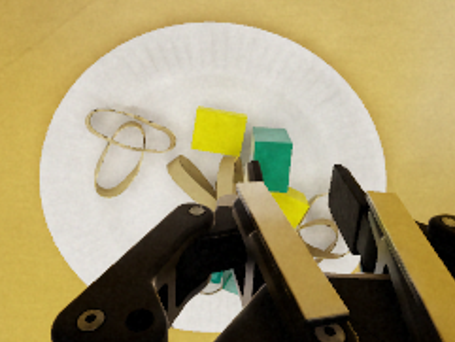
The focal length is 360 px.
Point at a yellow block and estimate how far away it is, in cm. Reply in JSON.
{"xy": [225, 129], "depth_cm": 23.0}
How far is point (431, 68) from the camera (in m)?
0.23
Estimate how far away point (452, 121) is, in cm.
24.2
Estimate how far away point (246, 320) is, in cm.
7.9
